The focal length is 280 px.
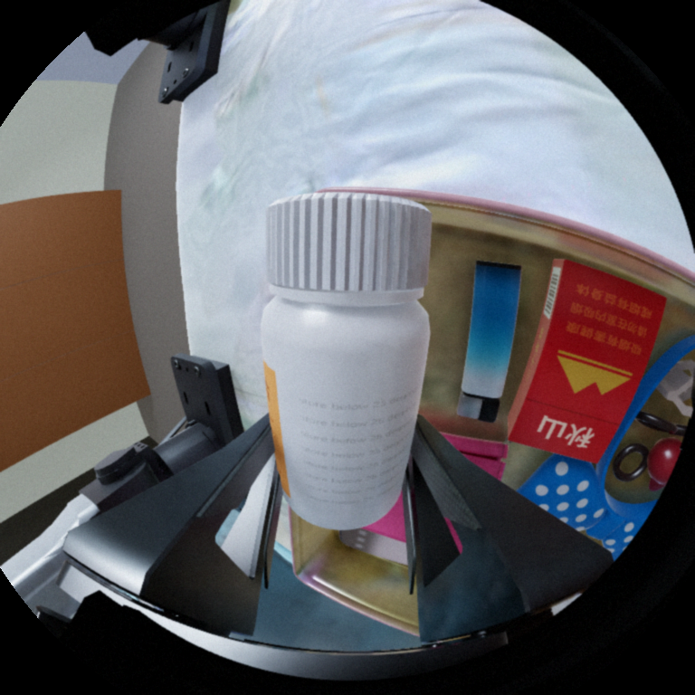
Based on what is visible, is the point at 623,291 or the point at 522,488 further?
the point at 522,488

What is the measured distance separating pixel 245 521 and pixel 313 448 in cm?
3.9

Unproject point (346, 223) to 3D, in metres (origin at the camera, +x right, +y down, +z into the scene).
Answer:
(0.000, -0.024, 0.051)

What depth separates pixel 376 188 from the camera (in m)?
0.076

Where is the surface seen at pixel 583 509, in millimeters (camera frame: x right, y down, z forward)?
(140, 96, 107)

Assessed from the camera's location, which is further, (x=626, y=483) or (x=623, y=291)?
(x=626, y=483)

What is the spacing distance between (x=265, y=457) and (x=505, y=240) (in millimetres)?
132

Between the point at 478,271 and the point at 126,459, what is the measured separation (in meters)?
0.265

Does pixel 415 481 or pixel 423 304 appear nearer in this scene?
pixel 415 481

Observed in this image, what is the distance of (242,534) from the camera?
72 mm

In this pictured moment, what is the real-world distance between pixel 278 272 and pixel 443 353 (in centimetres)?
10.8

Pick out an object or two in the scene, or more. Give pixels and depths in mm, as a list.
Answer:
- white pill bottle [354,427]: 65 mm
- blue gradient stick [479,387]: 127 mm
- red cigarette pack [615,345]: 80 mm

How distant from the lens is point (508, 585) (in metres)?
0.027

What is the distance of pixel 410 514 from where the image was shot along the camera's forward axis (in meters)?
0.079

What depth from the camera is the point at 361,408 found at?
0.064m

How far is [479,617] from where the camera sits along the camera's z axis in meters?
0.031

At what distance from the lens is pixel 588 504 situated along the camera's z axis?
105 mm

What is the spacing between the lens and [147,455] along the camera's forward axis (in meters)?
0.185
